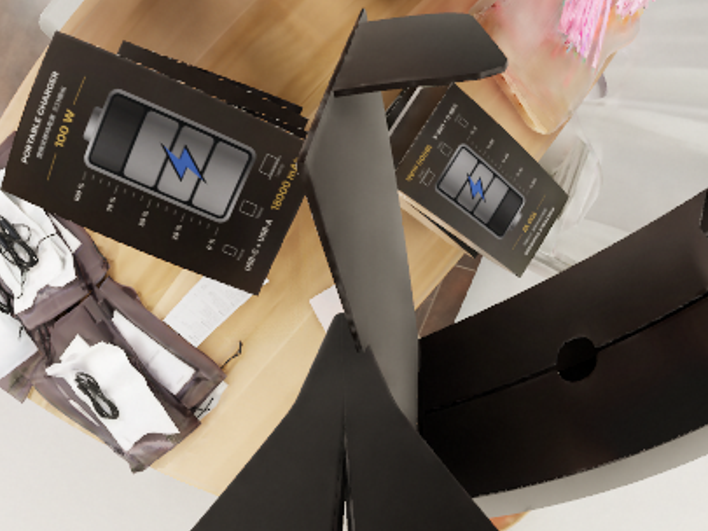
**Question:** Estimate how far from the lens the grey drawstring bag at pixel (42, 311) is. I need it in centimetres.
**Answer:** 40.4

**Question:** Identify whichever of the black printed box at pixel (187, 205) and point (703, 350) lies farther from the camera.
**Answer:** black printed box at pixel (187, 205)

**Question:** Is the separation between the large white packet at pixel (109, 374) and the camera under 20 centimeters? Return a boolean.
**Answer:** False

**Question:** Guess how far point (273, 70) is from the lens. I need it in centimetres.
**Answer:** 42.6

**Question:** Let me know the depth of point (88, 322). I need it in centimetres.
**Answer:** 43.5

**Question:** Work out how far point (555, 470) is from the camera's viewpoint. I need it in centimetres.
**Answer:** 13.3

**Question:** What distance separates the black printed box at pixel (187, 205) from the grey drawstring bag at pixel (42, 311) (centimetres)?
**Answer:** 35.2

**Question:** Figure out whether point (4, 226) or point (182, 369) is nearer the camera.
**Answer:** point (4, 226)

